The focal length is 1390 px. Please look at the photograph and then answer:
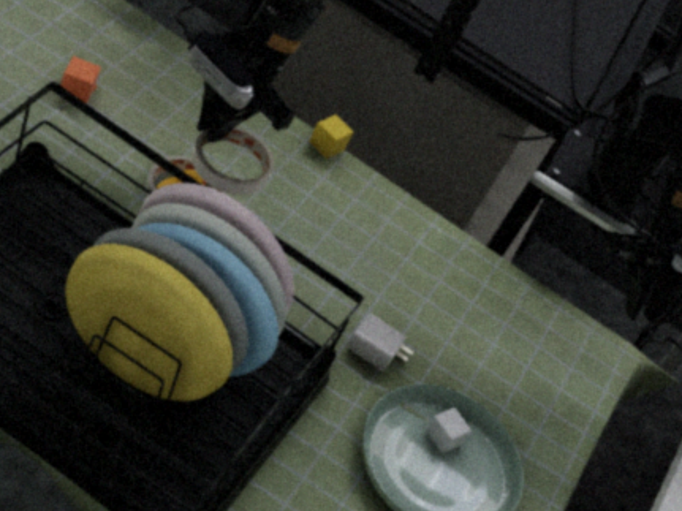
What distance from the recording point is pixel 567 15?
2022mm

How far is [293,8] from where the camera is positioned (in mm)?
1453

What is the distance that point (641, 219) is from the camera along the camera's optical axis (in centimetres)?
295.2

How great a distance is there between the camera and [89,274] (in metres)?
1.313

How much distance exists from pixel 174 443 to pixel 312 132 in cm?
54.6

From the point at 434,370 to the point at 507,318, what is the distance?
145 millimetres

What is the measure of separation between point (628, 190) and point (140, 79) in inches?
24.04

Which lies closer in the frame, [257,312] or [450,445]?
[257,312]

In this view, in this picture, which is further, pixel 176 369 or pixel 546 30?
pixel 546 30

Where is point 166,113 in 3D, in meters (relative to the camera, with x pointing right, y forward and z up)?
(-0.209, 1.692, 0.172)

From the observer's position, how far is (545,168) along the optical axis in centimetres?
206.9

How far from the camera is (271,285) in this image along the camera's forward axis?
4.415 feet

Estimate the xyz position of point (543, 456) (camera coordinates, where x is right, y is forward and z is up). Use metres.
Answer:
(0.227, 1.552, -0.225)

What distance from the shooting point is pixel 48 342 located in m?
1.405

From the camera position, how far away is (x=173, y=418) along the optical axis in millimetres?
1398

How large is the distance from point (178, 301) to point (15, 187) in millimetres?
336

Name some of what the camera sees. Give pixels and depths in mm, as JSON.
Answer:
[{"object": "yellow cube", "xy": [334, 135], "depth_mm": 1721}, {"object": "pale green plate", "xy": [399, 439], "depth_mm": 1491}, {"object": "black dish rack", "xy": [83, 399], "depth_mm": 1245}, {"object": "yellow plate", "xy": [208, 366], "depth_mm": 1309}, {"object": "white tape roll", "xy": [242, 135], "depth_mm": 1590}]

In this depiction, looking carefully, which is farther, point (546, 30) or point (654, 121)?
point (546, 30)
